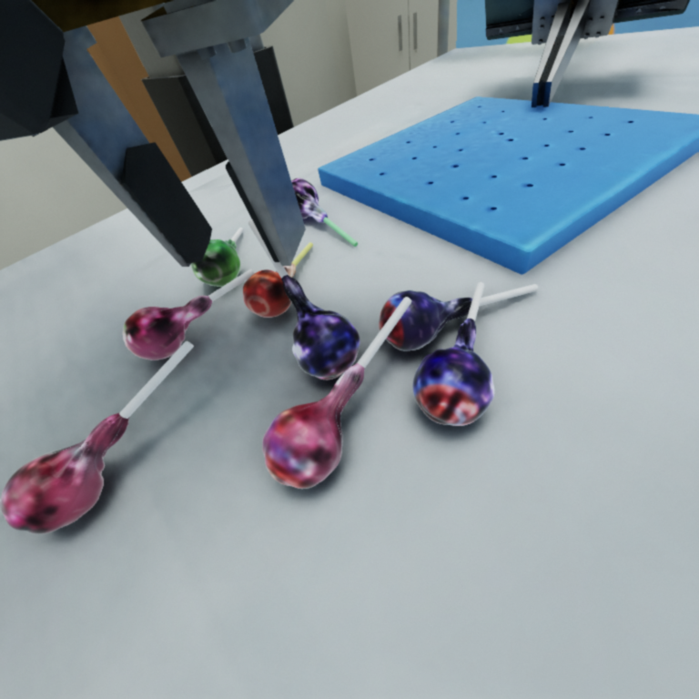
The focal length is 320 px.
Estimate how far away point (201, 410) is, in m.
0.143
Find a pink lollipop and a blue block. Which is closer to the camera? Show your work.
Pink lollipop: pixel (26, 503), depth: about 10.1 cm
Blue block: pixel (526, 208), depth: about 17.6 cm
Comparison: 10.1 < 17.6
Closer to the camera: pink lollipop
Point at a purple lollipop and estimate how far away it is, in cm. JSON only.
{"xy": [328, 335], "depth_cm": 12.3}
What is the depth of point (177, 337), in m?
0.160
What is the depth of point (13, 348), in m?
0.202
